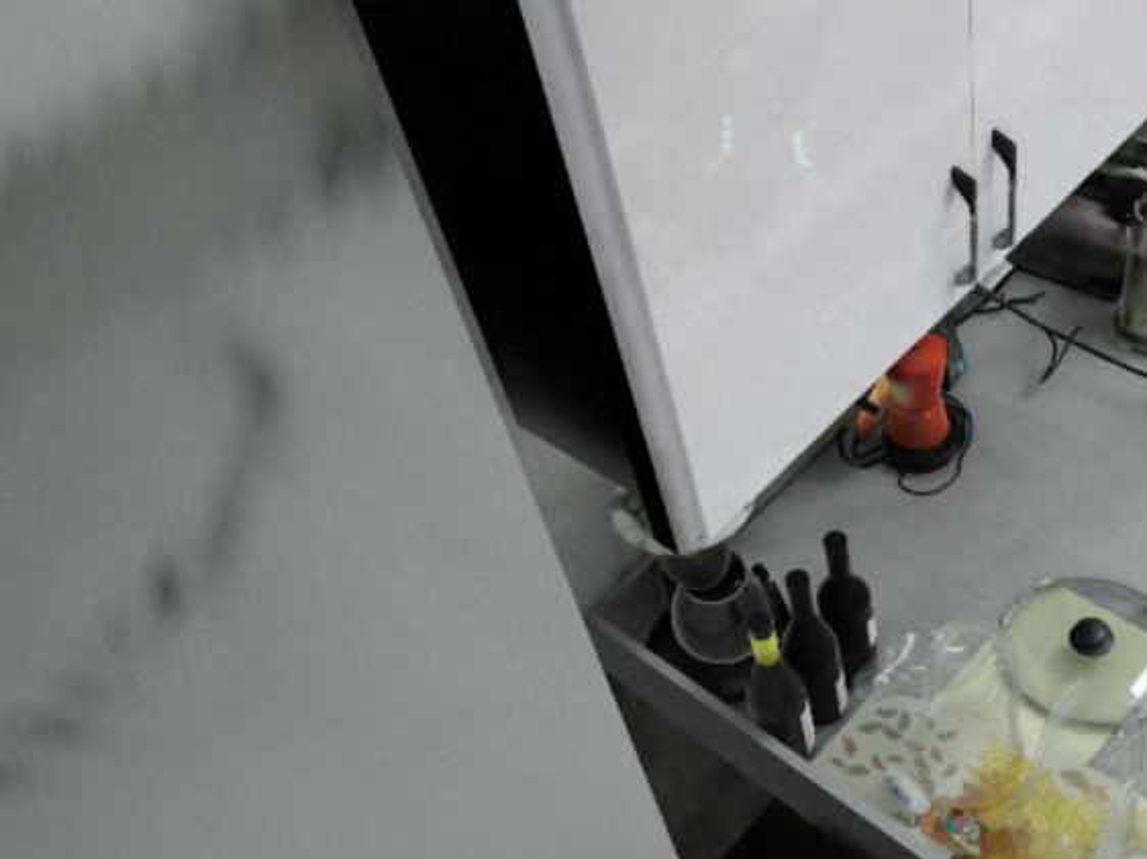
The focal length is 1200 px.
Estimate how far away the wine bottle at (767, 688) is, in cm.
156.4
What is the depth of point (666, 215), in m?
1.068
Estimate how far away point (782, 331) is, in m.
1.271
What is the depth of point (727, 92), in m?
1.062
